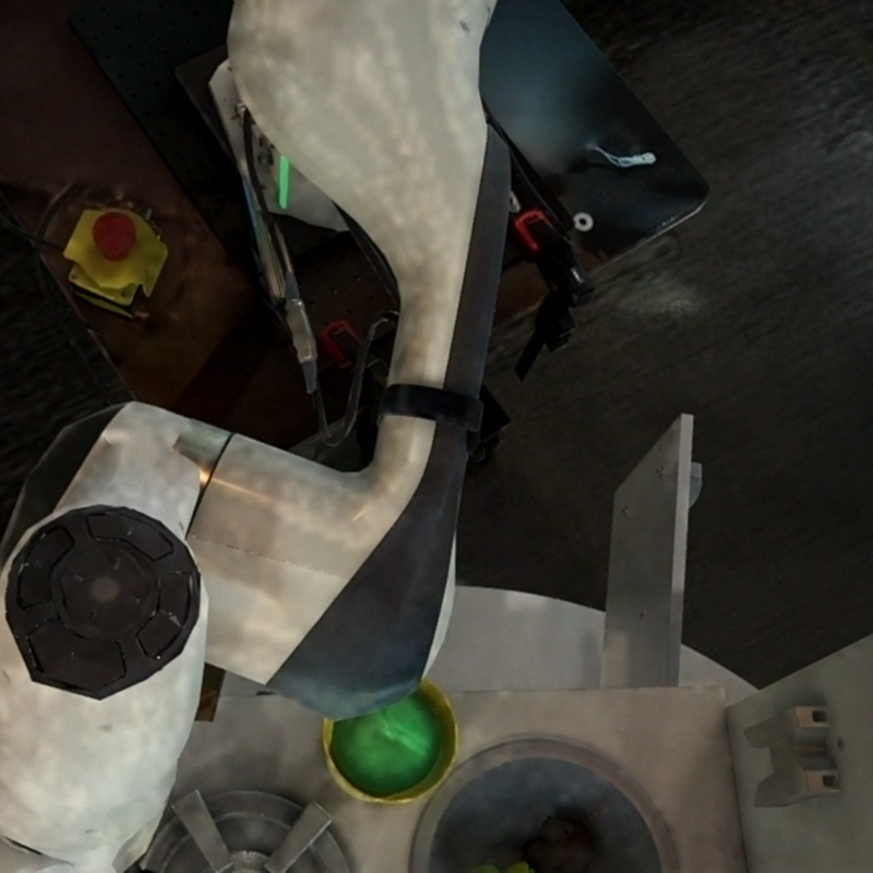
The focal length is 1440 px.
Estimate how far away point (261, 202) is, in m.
0.898
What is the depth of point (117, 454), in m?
0.576
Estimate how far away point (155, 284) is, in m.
1.361
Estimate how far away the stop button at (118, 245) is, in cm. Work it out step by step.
True size ≈ 9.4 cm
Edges: (92, 306), (133, 212)
Size in pixels = √((133 − 92)² + (306 − 212)²) = 103 px
Depth = focal length × true size / size in pixels = 1440 × 9.4 / 103 = 131.4 cm
